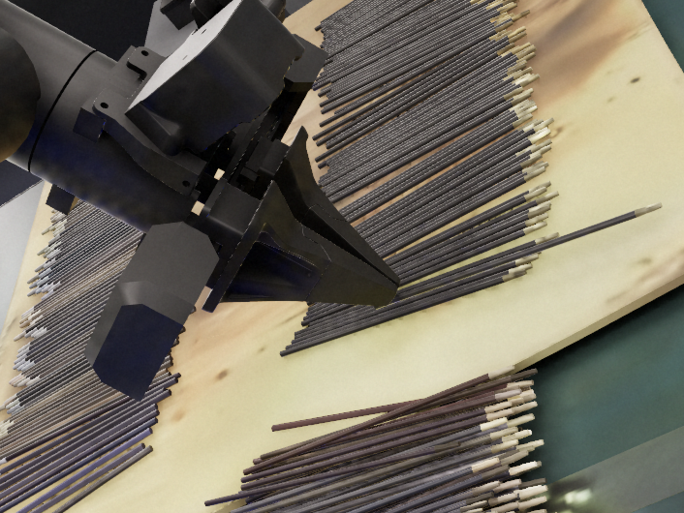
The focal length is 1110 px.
As the crow flies, the thin dark sticks at (371,440) to the thin dark stick at (402,296) is 6.7 cm.
The distance from pixel (392,324) to the dark grey rod at (352,123) is 18.8 cm.
The thin dark stick at (402,296) appears at a camera distance of 47.8 cm.
In this photo, of the thin dark sticks at (371,440) and the dark grey rod at (352,123), the one closer to the camera is the thin dark sticks.
Pixel (24,361) appears at a camera distance of 68.9 cm.
The distance from the camera to pixel (301,313) is 55.1 cm.
In this image, the depth of pixel (412,51) is roughly 66.8 cm.
The camera depth at pixel (323,237) is 46.3 cm.
